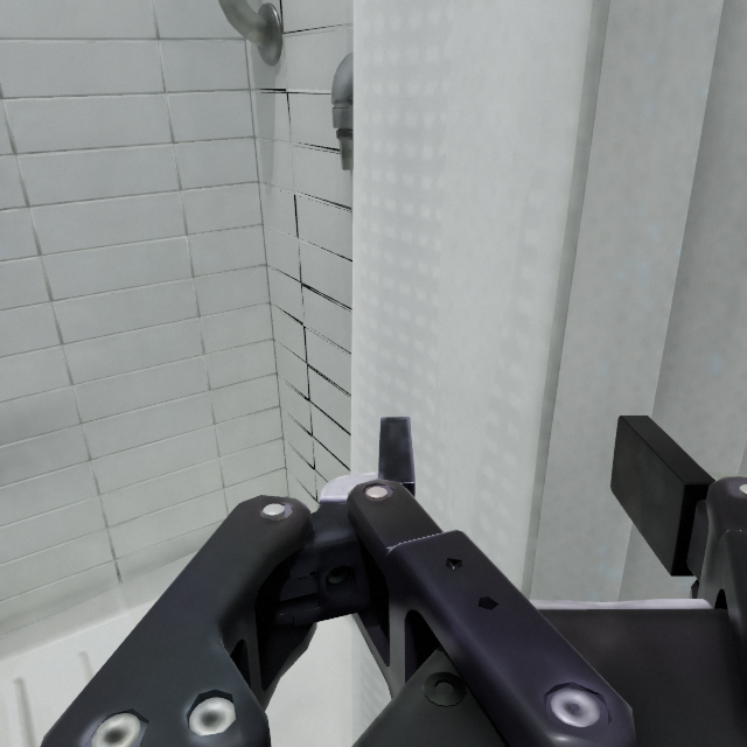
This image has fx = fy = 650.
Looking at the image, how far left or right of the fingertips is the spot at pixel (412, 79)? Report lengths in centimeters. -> 2.3 cm left
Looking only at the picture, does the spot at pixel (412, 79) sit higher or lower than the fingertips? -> higher
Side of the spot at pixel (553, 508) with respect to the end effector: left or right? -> right
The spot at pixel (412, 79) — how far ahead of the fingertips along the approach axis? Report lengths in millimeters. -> 68 mm
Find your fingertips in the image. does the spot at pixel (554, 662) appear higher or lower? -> lower
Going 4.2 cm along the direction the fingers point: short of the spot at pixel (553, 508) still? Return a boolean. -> true
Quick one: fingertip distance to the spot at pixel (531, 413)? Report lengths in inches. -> 0.6 in
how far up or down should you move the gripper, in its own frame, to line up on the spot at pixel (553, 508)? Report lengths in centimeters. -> 6.4 cm down
